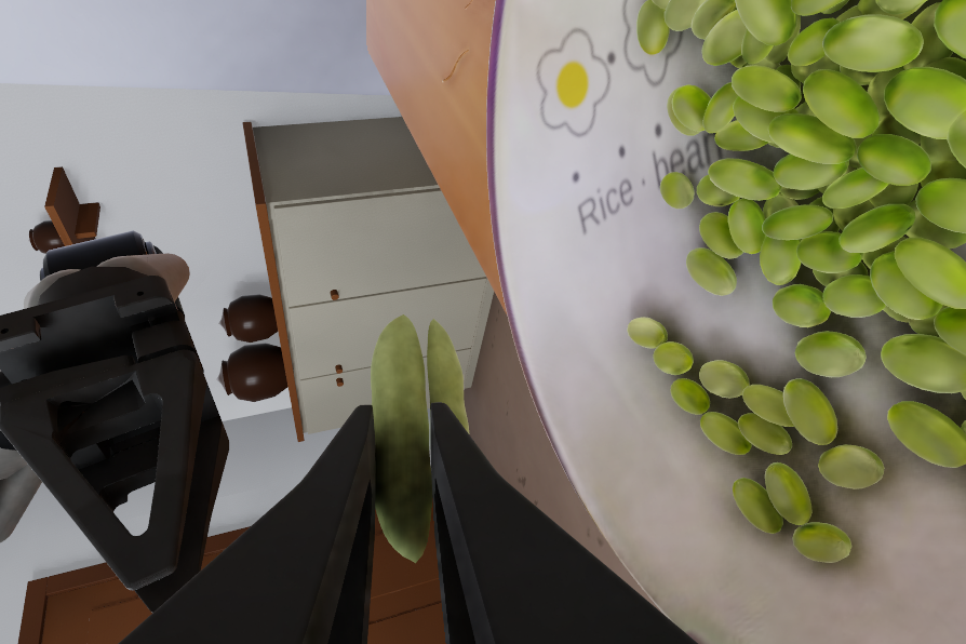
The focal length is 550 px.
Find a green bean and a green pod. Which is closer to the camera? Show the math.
Green bean: at (711, 373), depth ≈ 13.7 cm
Green pod: at (398, 453), depth ≈ 11.5 cm
Compare the depths: 11.5 < 13.7
Closer: green pod
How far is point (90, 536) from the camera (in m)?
0.18
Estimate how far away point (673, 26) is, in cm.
13.4
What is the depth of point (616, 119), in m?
0.17
